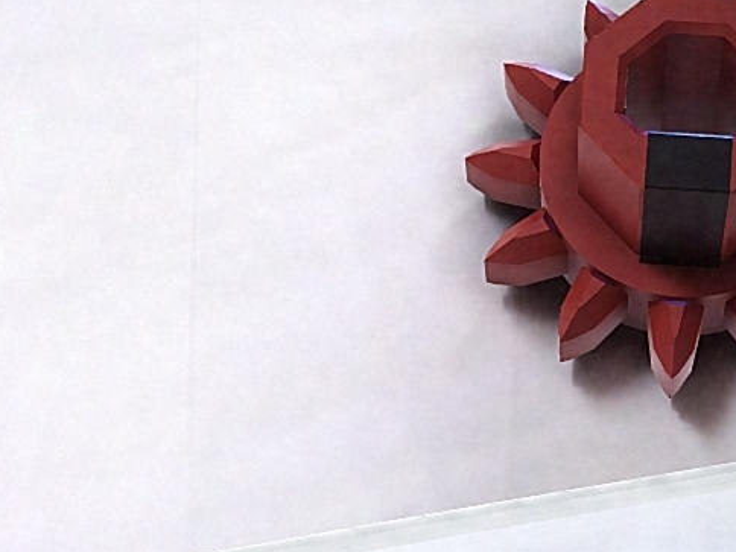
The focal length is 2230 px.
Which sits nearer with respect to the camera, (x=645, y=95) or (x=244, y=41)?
(x=645, y=95)

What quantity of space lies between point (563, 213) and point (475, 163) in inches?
0.51

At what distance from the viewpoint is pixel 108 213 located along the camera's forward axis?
0.273 metres

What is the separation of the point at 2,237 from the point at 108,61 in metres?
0.027

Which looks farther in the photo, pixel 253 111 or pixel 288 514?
pixel 253 111

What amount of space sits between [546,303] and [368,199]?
0.083 ft

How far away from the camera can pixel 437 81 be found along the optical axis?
27.6 cm

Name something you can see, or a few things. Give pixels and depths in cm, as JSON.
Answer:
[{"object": "red gear", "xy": [730, 143], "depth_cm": 23.5}]

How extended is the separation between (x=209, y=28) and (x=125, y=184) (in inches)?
0.92

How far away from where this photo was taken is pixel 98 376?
26.4 cm

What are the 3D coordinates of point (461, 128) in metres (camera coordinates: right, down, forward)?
(0.011, -0.018, 0.273)

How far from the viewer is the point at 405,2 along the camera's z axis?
0.920ft

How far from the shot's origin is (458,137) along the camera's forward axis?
0.272 m

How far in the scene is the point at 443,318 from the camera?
0.864ft

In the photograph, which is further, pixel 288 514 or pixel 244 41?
pixel 244 41

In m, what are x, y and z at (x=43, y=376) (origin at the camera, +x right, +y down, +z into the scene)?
(-0.038, 0.012, 0.265)

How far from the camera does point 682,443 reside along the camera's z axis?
25.5cm

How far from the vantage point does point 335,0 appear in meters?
0.281
